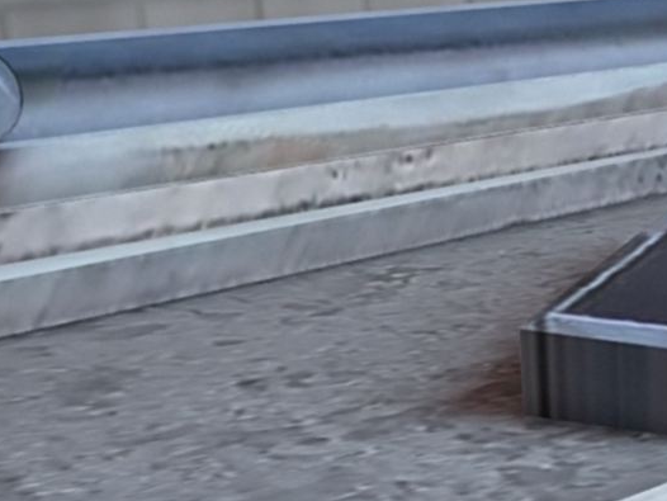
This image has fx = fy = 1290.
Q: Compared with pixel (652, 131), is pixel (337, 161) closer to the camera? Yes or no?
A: Yes.
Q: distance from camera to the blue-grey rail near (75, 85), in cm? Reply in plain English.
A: Depth: 42.3 cm.
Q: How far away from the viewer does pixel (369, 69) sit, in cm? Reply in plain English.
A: About 47.4 cm from the camera.
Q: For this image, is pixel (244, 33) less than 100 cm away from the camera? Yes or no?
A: Yes.
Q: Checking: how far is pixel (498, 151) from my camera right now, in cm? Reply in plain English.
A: Estimated at 48.0 cm.
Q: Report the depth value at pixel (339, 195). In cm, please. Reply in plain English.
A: 44.6 cm.
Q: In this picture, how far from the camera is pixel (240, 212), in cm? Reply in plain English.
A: The camera is 42.8 cm from pixel (240, 212).
